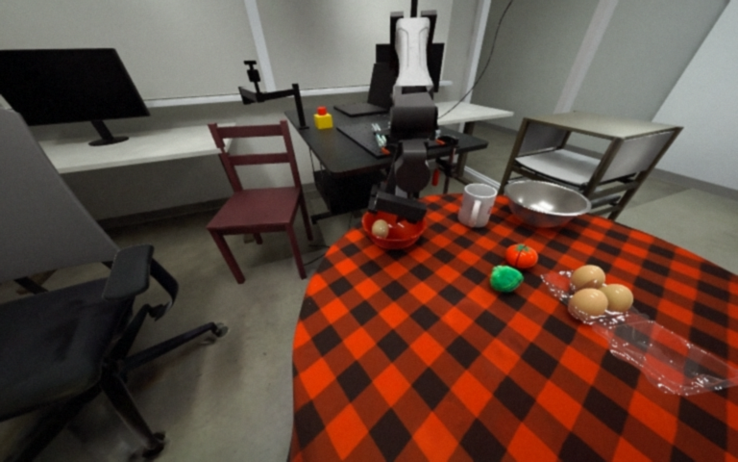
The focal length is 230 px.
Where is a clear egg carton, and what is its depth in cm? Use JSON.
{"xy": [636, 342], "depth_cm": 37.2}
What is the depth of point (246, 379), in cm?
101.9
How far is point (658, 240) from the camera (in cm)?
58.1
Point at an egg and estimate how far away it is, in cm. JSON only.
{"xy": [594, 304], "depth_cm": 37.7}
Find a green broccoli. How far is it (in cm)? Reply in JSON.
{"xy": [497, 275], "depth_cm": 45.3}
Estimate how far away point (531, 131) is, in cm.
147.7
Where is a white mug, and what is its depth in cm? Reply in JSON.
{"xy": [476, 212], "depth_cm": 57.9}
